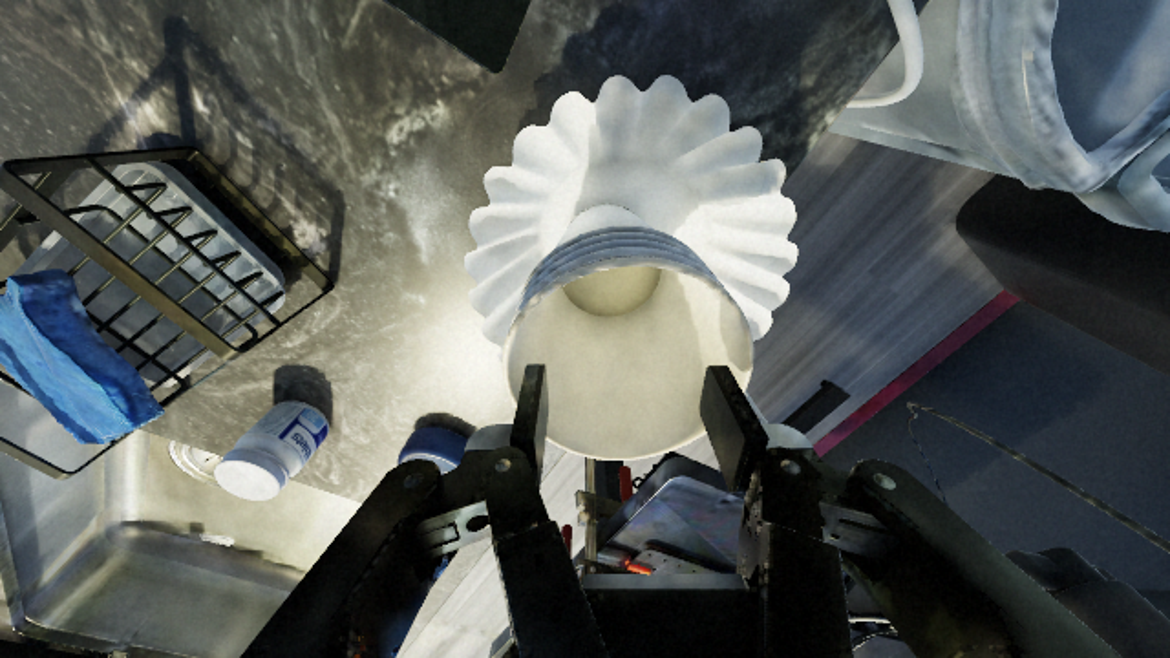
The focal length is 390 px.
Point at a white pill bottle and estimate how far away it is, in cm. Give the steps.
Pixel: (295, 426)
Edges: (261, 417), (310, 456)
Span in pixels = √((310 − 261)² + (456 − 417)²) = 63 px
Real span ≈ 4.9 cm
Distance = focal length × real span ÷ span in pixels = 390 × 4.9 ÷ 63 = 30.3 cm
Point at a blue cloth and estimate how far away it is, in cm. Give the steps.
Pixel: (99, 410)
Edges: (24, 388), (100, 336)
Span in pixels = √((100 − 24)² + (388 − 336)²) = 92 px
Real span ≈ 6.0 cm
Distance = focal length × real span ÷ span in pixels = 390 × 6.0 ÷ 92 = 25.4 cm
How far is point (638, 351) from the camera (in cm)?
20.8
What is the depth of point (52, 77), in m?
0.218
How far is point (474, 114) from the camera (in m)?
0.227
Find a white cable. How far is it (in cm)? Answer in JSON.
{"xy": [911, 81], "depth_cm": 22.6}
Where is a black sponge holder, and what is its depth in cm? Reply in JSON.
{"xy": [28, 203], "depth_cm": 16.3}
